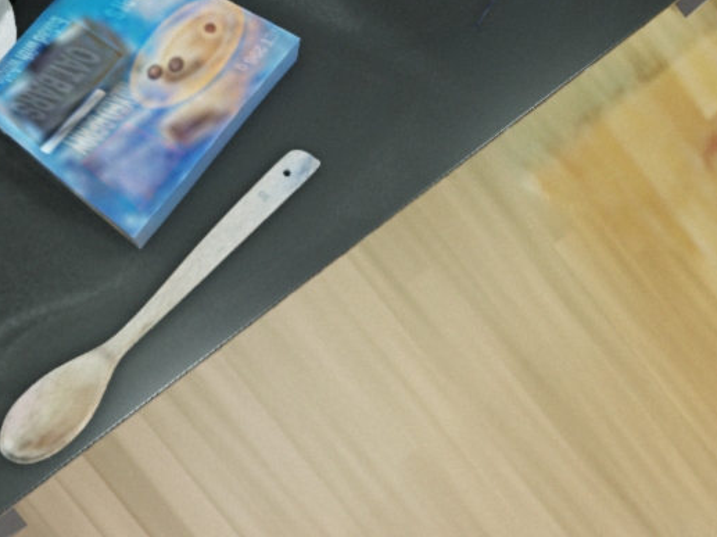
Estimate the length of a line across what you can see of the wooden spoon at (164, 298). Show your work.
True size ≈ 31.0 cm
Endpoints: (6, 457), (310, 154)
Apparent size = √((310 - 6)² + (457 - 154)²) = 429 px
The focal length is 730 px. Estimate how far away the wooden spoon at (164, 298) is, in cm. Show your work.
Depth = focal length · true size / apparent size = 730 · 31.0 / 429 = 52.8 cm
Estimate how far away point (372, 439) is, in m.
1.328
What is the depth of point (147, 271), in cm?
55.0
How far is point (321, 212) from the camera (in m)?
0.579
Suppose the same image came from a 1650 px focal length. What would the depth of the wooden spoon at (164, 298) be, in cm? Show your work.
Depth = focal length · true size / apparent size = 1650 · 31.0 / 429 = 119.2 cm
